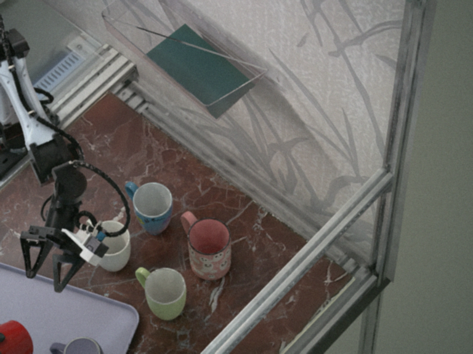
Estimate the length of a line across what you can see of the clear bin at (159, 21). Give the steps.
True span ≈ 14.4 cm
Opposite edges: (157, 73), (204, 18)
Span in pixels = √((204 - 157)² + (73 - 18)²) = 72 px
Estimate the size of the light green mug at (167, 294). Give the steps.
True span ≈ 10.7 cm
Opposite edges: (156, 269), (176, 316)
Span in pixels = √((176 - 156)² + (316 - 269)²) = 51 px
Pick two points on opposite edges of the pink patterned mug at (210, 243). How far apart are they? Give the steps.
True span ≈ 8.9 cm
Opposite edges: (188, 248), (230, 239)
Span in pixels = √((230 - 188)² + (248 - 239)²) = 43 px
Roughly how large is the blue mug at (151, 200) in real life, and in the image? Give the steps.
True span ≈ 10.7 cm
Opposite edges: (145, 184), (163, 230)
Span in pixels = √((163 - 145)² + (230 - 184)²) = 49 px
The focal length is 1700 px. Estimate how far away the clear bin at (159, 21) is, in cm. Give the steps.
Distance from the camera = focal length × true span / span in pixels = 1700 × 14.4 / 72 = 340.0 cm
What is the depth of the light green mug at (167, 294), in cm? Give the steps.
Distance from the camera = focal length × true span / span in pixels = 1700 × 10.7 / 51 = 356.7 cm
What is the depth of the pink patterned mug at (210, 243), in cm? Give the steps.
Distance from the camera = focal length × true span / span in pixels = 1700 × 8.9 / 43 = 351.9 cm
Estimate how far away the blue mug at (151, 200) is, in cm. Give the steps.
Distance from the camera = focal length × true span / span in pixels = 1700 × 10.7 / 49 = 371.2 cm
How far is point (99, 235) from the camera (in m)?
3.213
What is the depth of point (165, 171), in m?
3.667
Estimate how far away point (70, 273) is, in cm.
328.4
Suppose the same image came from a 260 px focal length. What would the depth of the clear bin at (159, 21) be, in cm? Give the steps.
Distance from the camera = focal length × true span / span in pixels = 260 × 14.4 / 72 = 52.0 cm
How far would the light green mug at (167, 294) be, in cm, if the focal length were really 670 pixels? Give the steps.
Distance from the camera = focal length × true span / span in pixels = 670 × 10.7 / 51 = 140.6 cm
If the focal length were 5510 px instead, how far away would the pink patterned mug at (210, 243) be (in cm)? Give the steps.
Distance from the camera = focal length × true span / span in pixels = 5510 × 8.9 / 43 = 1140.4 cm
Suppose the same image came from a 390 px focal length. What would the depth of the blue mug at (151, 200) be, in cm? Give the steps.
Distance from the camera = focal length × true span / span in pixels = 390 × 10.7 / 49 = 85.2 cm
